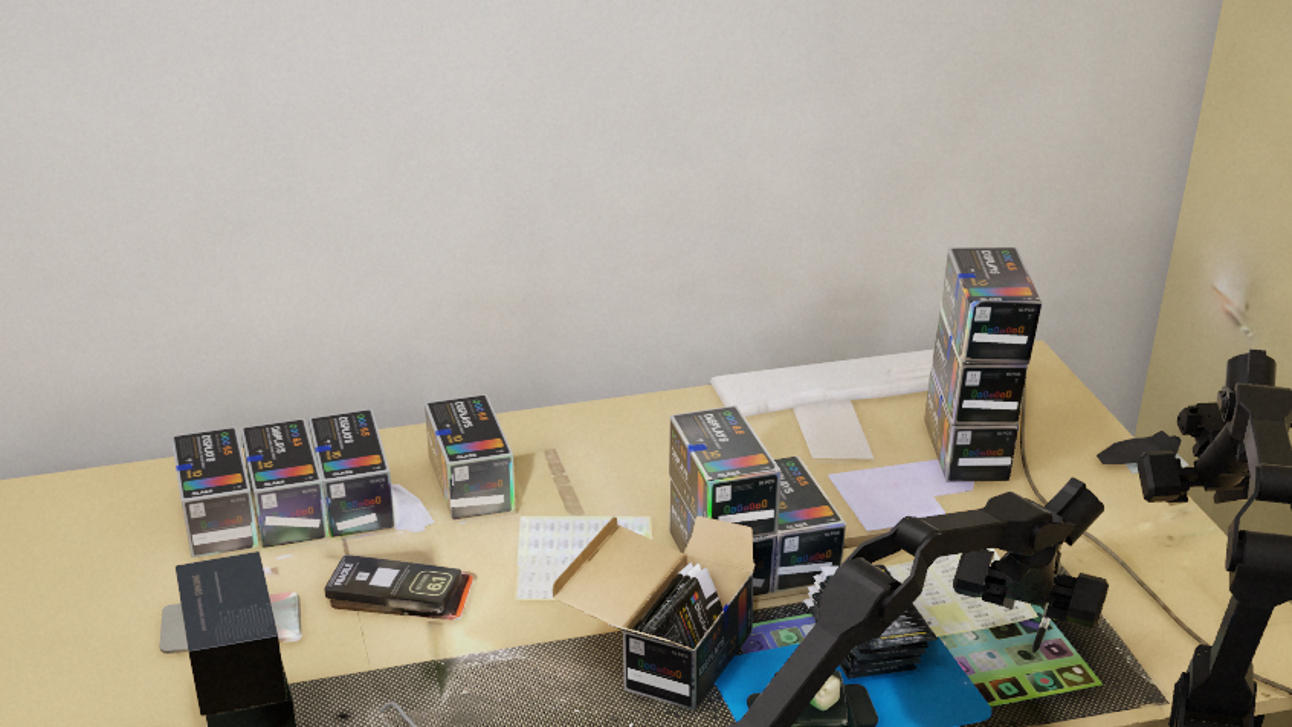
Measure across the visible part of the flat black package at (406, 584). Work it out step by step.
Actual size ≈ 17.6 cm
Endpoints: (331, 575), (453, 591)
Size in pixels = sqrt((453 - 331)^2 + (591 - 575)^2) = 123 px
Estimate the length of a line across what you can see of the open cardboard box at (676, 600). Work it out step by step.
Actual size ≈ 24.3 cm
Endpoints: (592, 539), (740, 647)
Size in pixels = sqrt((740 - 592)^2 + (647 - 539)^2) = 183 px
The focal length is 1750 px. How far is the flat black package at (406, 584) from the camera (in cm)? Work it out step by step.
Distance from the camera = focal length * actual size / size in pixels = 1750 * 17.6 / 123 = 250.4 cm
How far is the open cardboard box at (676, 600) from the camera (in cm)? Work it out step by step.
Distance from the camera = focal length * actual size / size in pixels = 1750 * 24.3 / 183 = 232.4 cm
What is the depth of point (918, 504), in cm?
261.4
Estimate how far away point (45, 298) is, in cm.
267.7
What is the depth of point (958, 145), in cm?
288.8
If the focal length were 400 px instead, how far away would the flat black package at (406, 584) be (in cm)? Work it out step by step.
Distance from the camera = focal length * actual size / size in pixels = 400 * 17.6 / 123 = 57.2 cm
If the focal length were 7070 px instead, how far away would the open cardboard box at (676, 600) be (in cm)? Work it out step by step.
Distance from the camera = focal length * actual size / size in pixels = 7070 * 24.3 / 183 = 938.8 cm
